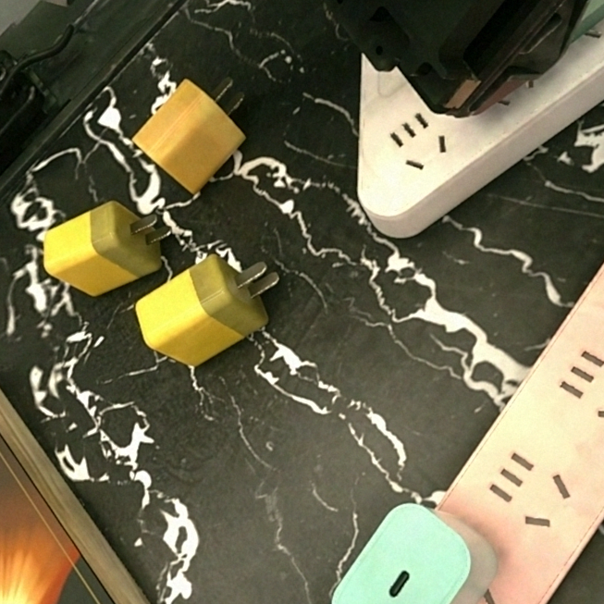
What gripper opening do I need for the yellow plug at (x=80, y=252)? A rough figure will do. Side to side, the width of the yellow plug at (x=80, y=252) is about 6 centimetres.
